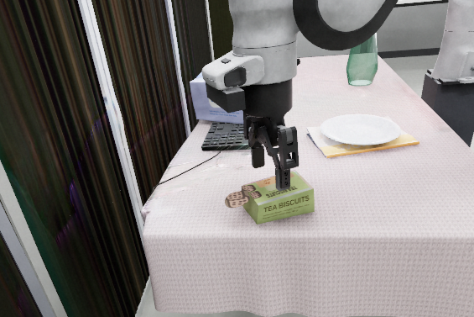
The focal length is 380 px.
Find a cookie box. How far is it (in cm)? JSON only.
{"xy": [263, 195], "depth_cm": 63.1}
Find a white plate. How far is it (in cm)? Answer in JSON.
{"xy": [351, 129], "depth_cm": 91.8}
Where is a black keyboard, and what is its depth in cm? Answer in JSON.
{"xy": [217, 133], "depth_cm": 97.5}
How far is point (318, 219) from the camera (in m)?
0.64
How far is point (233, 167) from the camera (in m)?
0.83
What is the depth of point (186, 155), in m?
0.91
